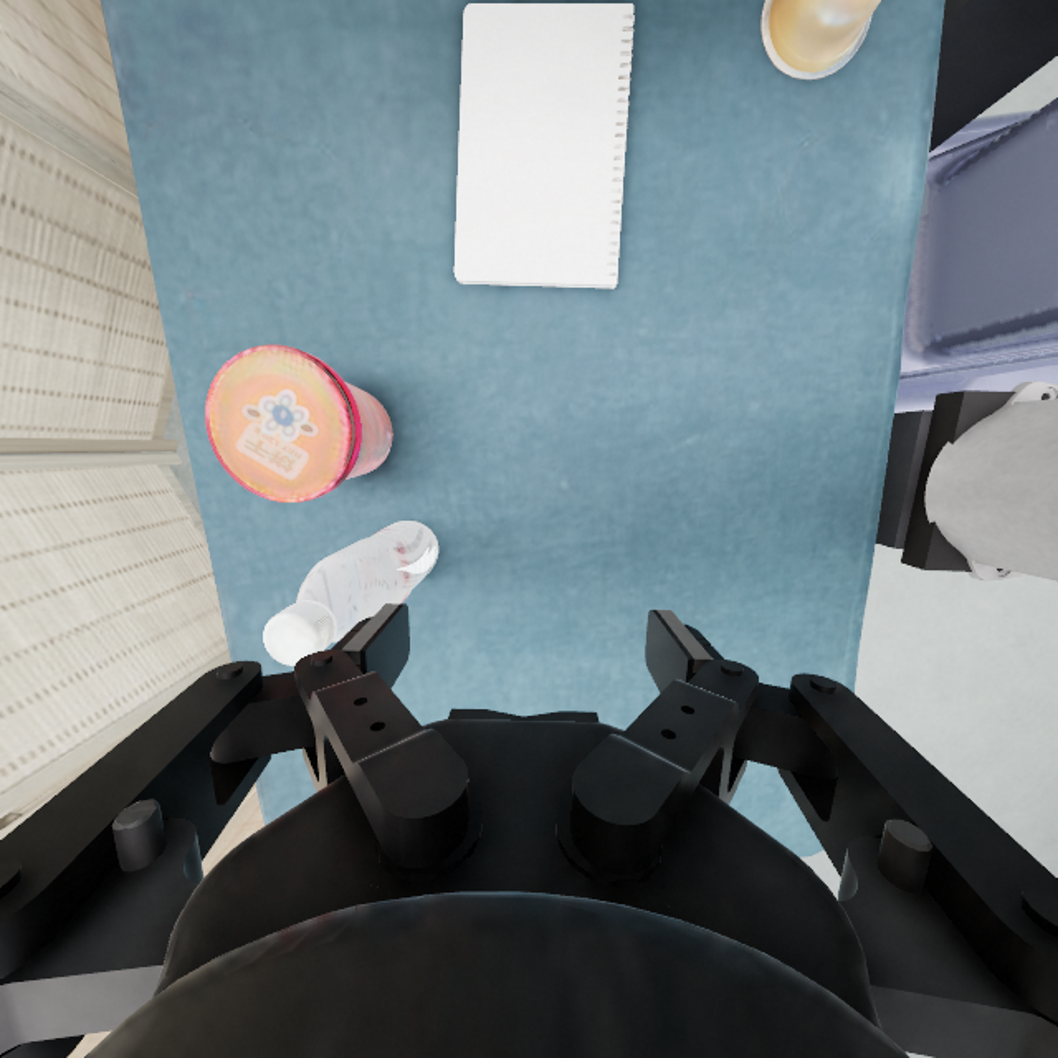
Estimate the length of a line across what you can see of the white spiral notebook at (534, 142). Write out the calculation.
Real size ≈ 14.4 cm
Edge pixels: (459, 140), (624, 146)
Size in pixels = √((624 - 459)² + (146 - 140)²) = 165 px
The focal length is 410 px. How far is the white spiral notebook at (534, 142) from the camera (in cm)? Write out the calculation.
Distance from the camera = focal length · real size / size in pixels = 410 · 14.4 / 165 = 35.8 cm
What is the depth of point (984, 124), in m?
0.629
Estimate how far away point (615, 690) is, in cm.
46.6
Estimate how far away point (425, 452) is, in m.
0.420
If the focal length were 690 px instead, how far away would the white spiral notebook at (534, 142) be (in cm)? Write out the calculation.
Distance from the camera = focal length · real size / size in pixels = 690 · 14.4 / 165 = 60.2 cm
